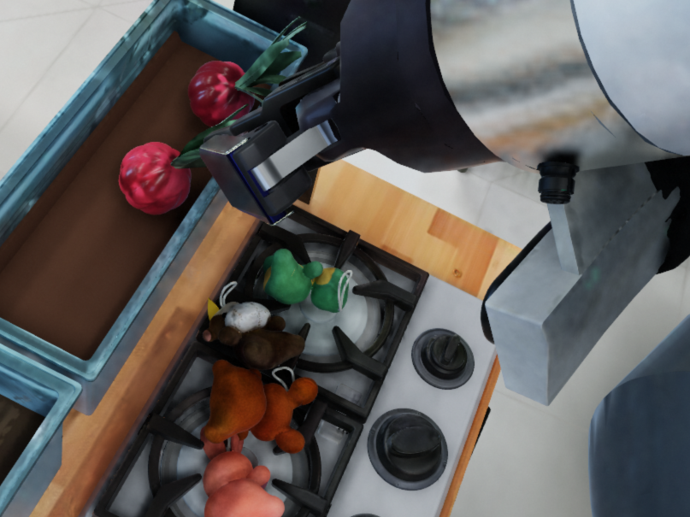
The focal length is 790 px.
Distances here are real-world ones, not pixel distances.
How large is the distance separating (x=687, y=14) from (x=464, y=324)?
18.65 inches

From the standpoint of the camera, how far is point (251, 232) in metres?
0.62

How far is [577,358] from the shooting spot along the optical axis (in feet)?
0.84

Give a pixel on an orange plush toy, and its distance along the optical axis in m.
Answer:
(267,403), 0.512 m

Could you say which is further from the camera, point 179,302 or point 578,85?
point 179,302

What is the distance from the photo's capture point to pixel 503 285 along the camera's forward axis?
247mm

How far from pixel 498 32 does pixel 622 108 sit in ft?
0.12

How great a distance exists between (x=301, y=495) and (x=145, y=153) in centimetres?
24.0

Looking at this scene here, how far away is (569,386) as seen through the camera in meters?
1.31

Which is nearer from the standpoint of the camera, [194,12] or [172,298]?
[194,12]

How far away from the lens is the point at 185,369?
0.54 metres

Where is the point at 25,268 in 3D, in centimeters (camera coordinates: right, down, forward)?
(-17.9, 0.6, 43.3)

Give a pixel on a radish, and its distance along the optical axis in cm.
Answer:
(150, 166), 43.9 cm

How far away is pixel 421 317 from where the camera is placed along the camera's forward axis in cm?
62.0

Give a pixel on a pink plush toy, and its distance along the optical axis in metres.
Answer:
(246, 511), 0.464 metres

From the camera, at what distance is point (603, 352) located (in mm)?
1356

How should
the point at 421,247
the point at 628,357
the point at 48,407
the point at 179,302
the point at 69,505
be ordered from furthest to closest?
1. the point at 628,357
2. the point at 421,247
3. the point at 179,302
4. the point at 69,505
5. the point at 48,407

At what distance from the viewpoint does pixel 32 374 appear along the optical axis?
0.37 metres

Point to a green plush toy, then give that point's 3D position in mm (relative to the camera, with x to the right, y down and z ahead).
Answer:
[333, 287], at (-8, 21, 564)

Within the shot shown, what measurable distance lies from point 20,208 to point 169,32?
0.17 meters

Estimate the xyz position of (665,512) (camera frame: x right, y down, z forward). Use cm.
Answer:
(5.3, 4.2, 13.1)
